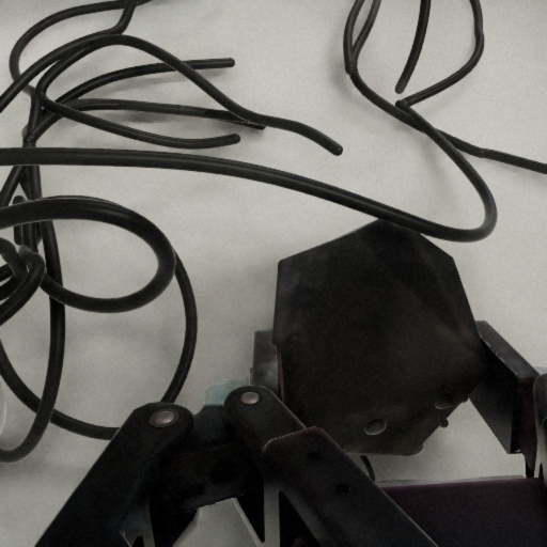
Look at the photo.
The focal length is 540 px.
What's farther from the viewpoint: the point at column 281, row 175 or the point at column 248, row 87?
The point at column 248, row 87
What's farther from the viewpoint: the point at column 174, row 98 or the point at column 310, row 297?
The point at column 174, row 98
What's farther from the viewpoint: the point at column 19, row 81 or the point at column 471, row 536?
The point at column 19, row 81
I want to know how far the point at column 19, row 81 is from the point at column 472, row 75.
19.2 centimeters
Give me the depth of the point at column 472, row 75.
24.5 centimeters
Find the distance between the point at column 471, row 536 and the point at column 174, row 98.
20.9 centimeters
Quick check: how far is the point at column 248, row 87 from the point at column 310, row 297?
13.0 centimeters
